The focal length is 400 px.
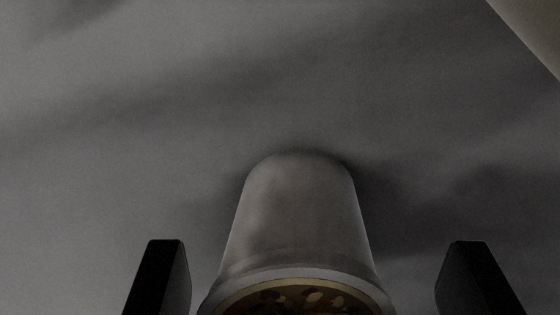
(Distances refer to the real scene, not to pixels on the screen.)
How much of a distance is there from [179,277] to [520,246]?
12.5cm

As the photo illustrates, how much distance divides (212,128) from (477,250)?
0.074 m

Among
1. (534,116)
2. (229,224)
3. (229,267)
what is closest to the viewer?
(229,267)

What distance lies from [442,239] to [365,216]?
0.104 feet

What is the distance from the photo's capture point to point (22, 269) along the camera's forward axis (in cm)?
14.9

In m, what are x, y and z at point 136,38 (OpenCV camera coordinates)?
(-0.035, -0.029, 0.098)

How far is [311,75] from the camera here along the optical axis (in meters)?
0.105

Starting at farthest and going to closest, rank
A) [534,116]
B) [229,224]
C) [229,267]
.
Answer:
[229,224]
[534,116]
[229,267]

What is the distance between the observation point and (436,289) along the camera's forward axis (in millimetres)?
99

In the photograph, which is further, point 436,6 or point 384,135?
point 384,135

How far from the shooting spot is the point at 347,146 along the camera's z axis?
0.388ft

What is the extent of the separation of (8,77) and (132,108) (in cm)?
3.2

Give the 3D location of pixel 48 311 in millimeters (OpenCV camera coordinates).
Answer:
(-96, 64, 165)

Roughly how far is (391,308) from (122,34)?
91 mm

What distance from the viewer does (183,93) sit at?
107 millimetres

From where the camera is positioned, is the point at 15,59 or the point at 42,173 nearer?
the point at 15,59

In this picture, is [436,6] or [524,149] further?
[524,149]

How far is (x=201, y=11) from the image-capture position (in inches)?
3.73

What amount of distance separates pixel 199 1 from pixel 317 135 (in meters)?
0.048

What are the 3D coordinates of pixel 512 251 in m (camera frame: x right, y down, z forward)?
(0.086, 0.035, 0.147)

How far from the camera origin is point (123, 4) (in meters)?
0.093

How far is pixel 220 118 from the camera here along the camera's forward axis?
112 millimetres

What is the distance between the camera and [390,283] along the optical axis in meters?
0.157
